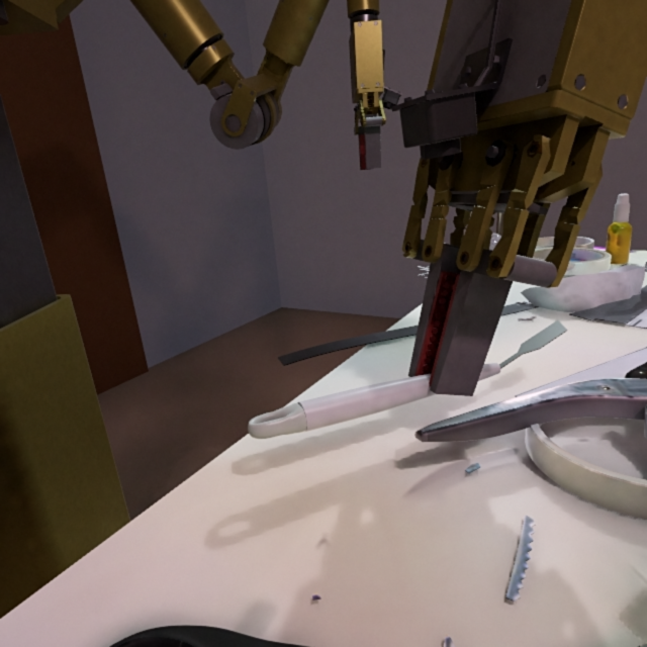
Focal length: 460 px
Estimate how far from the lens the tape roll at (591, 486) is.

The depth of the tape roll at (591, 486) is 7.0 inches.

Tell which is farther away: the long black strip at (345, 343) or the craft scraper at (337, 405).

From the camera's viewpoint, the farther of the long black strip at (345, 343) and the craft scraper at (337, 405) is the long black strip.

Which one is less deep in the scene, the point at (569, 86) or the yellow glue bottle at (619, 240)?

From the camera's viewpoint, the closer of the point at (569, 86) and the yellow glue bottle at (619, 240) is the point at (569, 86).

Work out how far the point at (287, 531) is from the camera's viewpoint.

From the viewpoint of this photo, the point at (287, 531) is 7.1 inches away.

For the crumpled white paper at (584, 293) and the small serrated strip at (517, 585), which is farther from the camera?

Of the crumpled white paper at (584, 293) and the small serrated strip at (517, 585), the more remote from the camera is the crumpled white paper.

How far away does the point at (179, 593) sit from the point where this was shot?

The distance between the lens and the point at (179, 593) is 6.2 inches.

